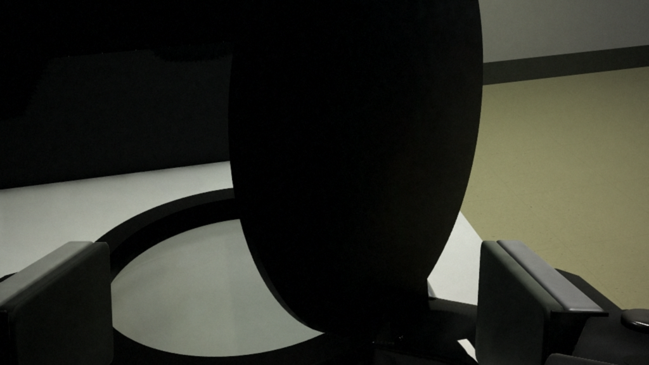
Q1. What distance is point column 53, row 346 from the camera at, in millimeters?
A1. 93 millimeters.

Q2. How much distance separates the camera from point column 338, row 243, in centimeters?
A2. 16.8 centimeters.

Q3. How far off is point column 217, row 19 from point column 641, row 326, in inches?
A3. 31.3 inches.

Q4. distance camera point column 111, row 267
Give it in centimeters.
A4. 25.5 centimeters.

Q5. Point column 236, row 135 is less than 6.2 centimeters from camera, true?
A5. No.

